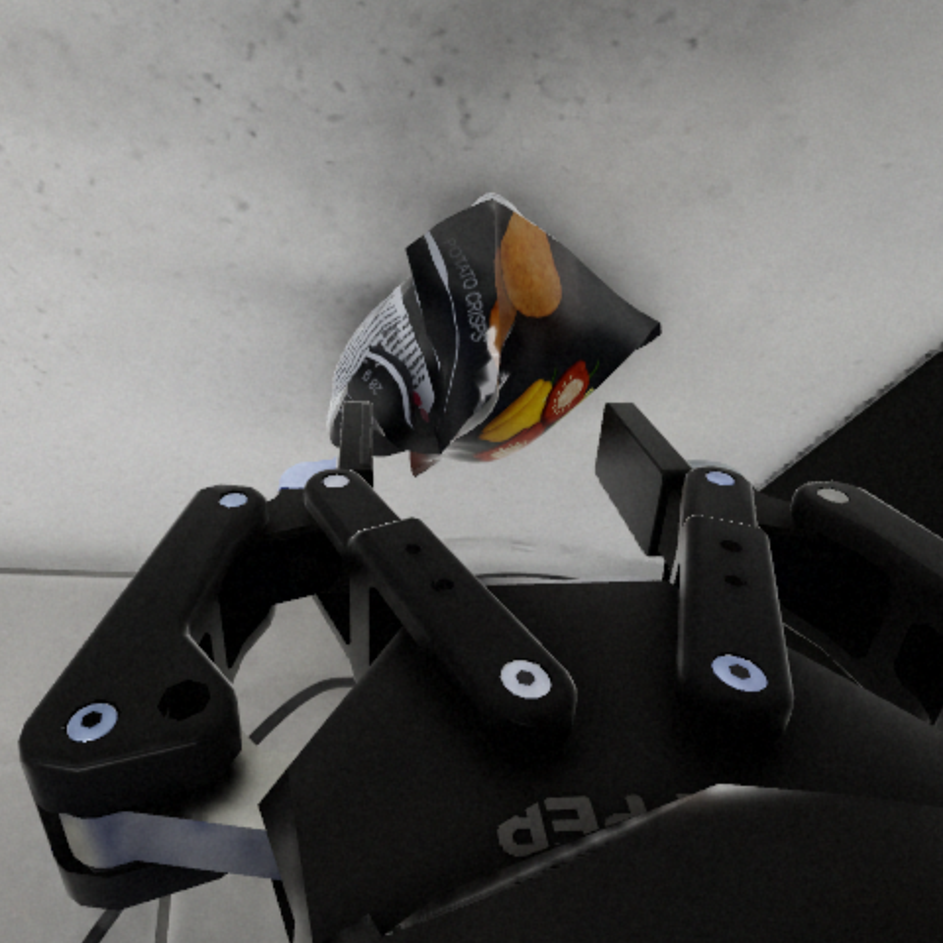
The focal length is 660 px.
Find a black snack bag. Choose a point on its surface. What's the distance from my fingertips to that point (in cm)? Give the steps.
Where the fingertips would meet: at (483, 429), depth ≈ 17.5 cm
Black snack bag: at (476, 334), depth ≈ 19.3 cm
Forward = object depth − fingertip depth = 19.3 − 17.5 = 1.8 cm
Right of the fingertips ≈ 0.1 cm
Down from the fingertips ≈ -2.8 cm
Distance = √(forward² + right² + down²) = √(1.8² + 0.1² + (-2.8)²) = 3.3 cm
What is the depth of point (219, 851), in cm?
7.6
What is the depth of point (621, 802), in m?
0.069
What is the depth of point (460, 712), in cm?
7.9
